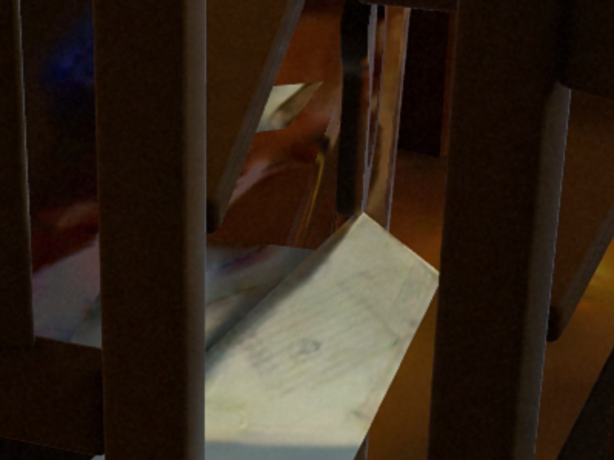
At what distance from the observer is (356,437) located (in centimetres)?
223.7

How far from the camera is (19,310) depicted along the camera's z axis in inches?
80.76

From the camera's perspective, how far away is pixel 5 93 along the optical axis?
1935 millimetres

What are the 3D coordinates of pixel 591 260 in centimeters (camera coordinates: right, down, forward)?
(15.4, 1.7, 198.8)

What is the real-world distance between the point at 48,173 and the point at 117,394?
0.414 m

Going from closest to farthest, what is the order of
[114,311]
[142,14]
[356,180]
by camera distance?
[142,14] < [114,311] < [356,180]

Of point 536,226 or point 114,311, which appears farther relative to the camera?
point 114,311

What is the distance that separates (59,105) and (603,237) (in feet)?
1.962

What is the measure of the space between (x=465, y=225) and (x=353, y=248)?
0.497 metres

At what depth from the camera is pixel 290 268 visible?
236.4 cm

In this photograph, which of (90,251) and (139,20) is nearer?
(139,20)

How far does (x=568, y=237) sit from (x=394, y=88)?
0.520 m

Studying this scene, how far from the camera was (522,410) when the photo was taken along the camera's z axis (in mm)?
1958

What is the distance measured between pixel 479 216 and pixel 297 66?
2.243ft

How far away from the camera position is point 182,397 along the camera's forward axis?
2049 millimetres

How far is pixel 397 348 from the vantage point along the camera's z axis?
2.290 m

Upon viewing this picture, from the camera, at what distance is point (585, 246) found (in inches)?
78.30

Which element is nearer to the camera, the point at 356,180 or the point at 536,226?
the point at 536,226

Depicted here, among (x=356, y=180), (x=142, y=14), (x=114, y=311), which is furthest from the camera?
(x=356, y=180)

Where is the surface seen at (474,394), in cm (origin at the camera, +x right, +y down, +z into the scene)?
(8.9, 8.7, 194.6)

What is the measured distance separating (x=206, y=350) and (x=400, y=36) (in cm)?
33.2

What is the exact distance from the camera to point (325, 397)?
7.422 ft

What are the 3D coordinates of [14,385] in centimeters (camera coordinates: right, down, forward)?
(-16.7, 8.9, 208.9)
